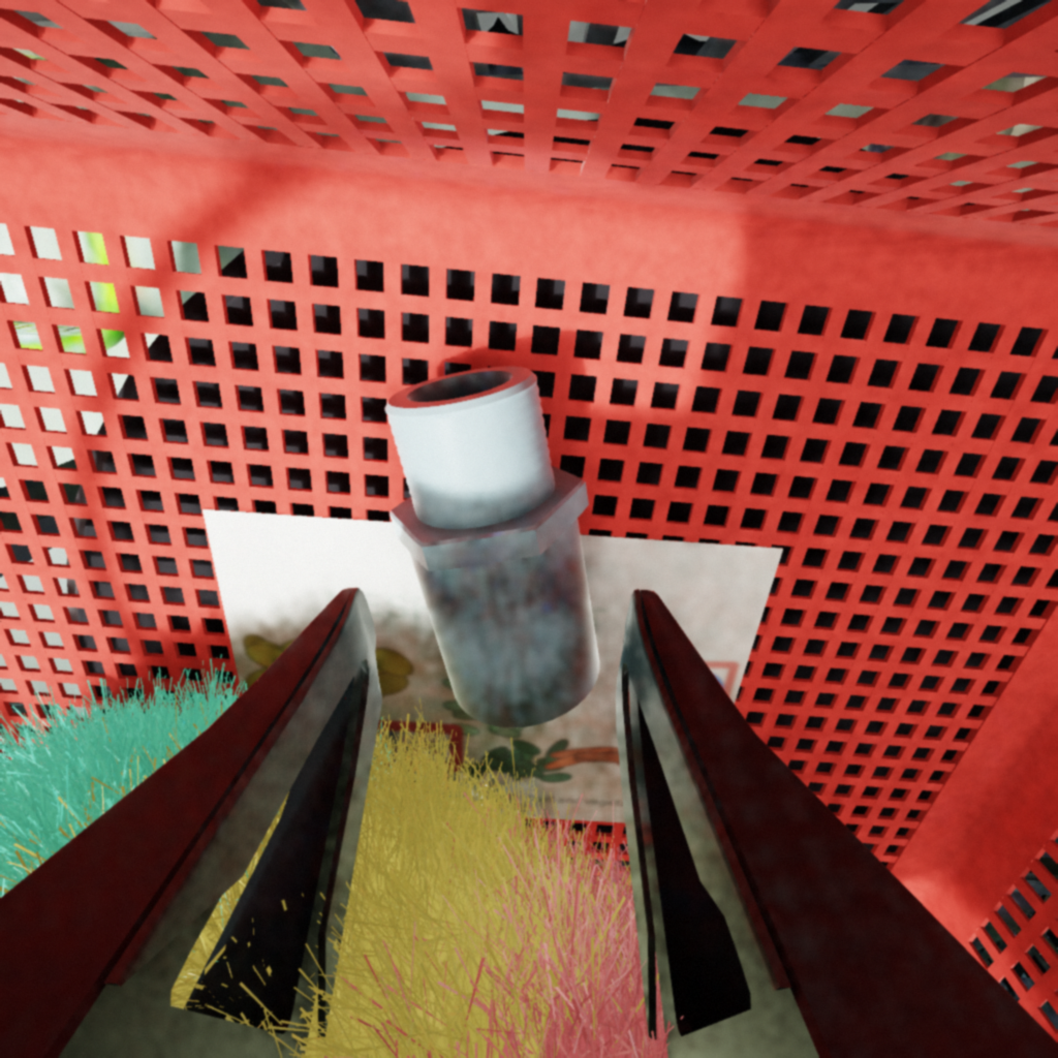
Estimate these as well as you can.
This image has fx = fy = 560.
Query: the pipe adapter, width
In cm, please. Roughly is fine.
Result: 3 centimetres
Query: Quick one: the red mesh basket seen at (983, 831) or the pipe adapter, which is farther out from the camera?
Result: the red mesh basket
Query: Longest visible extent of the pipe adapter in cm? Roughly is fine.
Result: 7 centimetres
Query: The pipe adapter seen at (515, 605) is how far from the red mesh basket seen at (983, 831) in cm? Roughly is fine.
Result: 16 centimetres
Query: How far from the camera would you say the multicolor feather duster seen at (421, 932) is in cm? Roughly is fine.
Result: 9 centimetres
